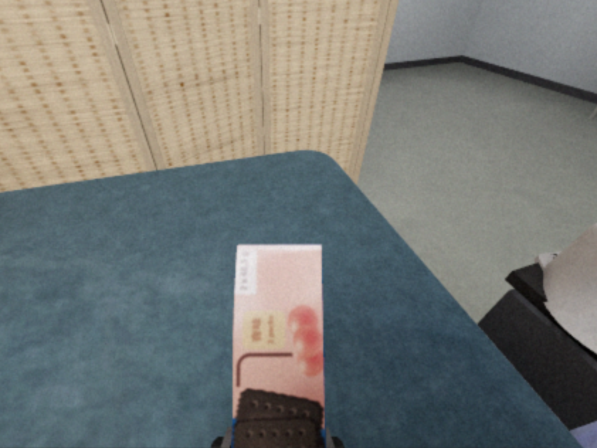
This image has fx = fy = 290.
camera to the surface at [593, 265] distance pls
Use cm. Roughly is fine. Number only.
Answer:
33
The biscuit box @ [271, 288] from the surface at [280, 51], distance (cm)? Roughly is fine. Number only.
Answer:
117
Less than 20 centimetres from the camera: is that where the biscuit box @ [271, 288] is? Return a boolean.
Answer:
true
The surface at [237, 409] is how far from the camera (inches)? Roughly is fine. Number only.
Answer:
6
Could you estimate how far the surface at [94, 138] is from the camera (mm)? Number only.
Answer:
845
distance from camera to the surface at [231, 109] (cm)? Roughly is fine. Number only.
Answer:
112
